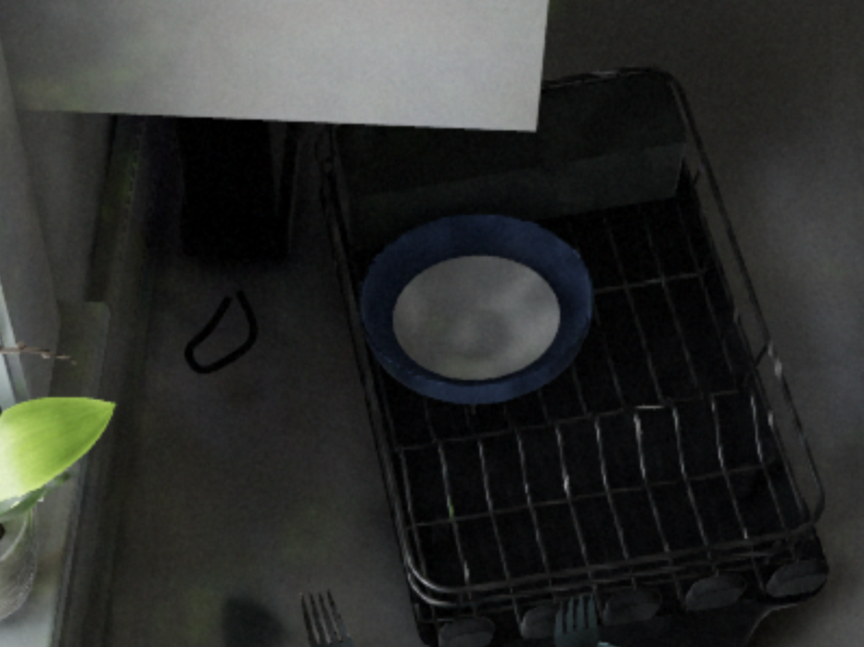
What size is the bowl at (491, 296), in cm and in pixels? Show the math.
Actual size ≈ 12.9 cm
Edge pixels: (392, 318), (560, 318)
Size in the image = 560 - 392 = 168 px
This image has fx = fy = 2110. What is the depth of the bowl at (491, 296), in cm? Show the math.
Depth = focal length · actual size / size in the image = 2110 · 12.9 / 168 = 162.0 cm
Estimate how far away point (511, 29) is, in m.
1.198
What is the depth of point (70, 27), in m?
1.242
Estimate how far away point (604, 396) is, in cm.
167.9
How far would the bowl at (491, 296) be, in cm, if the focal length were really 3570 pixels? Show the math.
Depth = focal length · actual size / size in the image = 3570 · 12.9 / 168 = 274.1 cm
